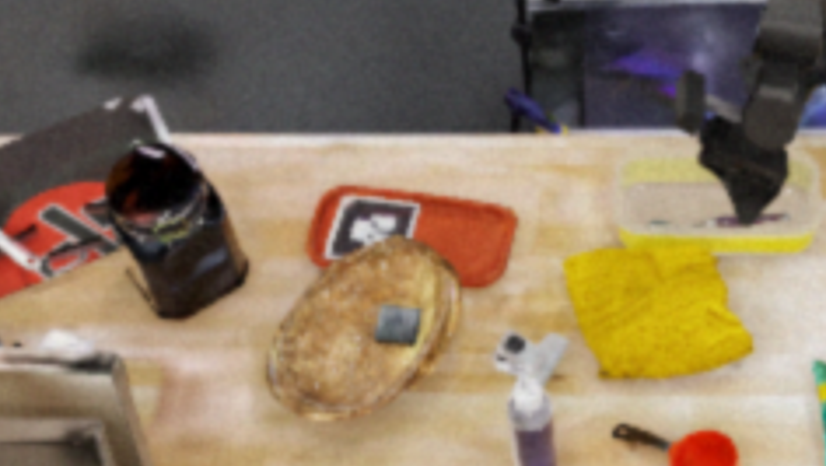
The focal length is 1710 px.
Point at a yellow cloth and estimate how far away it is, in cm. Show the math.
Position in the image: (642, 299)
Edge pixels: (581, 327), (727, 291)
Size in the image = sqrt((727 - 581)^2 + (327 - 291)^2) = 150 px
Real size ≈ 16.9 cm
Depth = focal length * real size / size in the image = 1710 * 16.9 / 150 = 192.7 cm
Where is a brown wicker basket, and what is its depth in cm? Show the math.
Position in the image: (435, 292)
Edge pixels: (314, 406), (414, 238)
Size in the image = sqrt((414 - 314)^2 + (406 - 238)^2) = 196 px
Real size ≈ 22.1 cm
Depth = focal length * real size / size in the image = 1710 * 22.1 / 196 = 192.8 cm
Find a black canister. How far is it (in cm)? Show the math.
Position in the image: (145, 208)
Edge pixels: (129, 145), (209, 306)
Size in the image = sqrt((209 - 129)^2 + (306 - 145)^2) = 180 px
Real size ≈ 21.2 cm
Depth = focal length * real size / size in the image = 1710 * 21.2 / 180 = 201.4 cm
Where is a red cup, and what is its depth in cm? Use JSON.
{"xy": [701, 460], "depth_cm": 183.1}
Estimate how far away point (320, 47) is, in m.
3.529
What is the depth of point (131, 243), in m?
1.889
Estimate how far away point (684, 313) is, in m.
1.859
